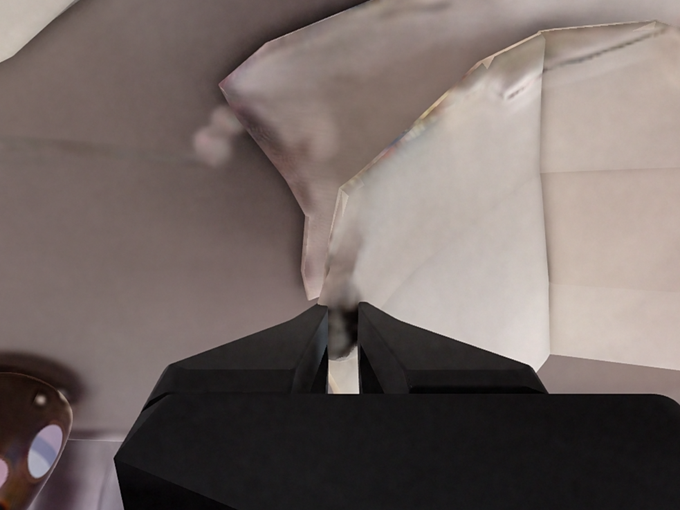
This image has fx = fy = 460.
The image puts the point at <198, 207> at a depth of 9.8 inches.
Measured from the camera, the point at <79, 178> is 9.2 inches away.
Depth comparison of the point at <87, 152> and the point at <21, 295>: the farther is the point at <21, 295>.
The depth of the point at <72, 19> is 7.4 inches.
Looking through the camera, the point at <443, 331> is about 7.3 inches away.
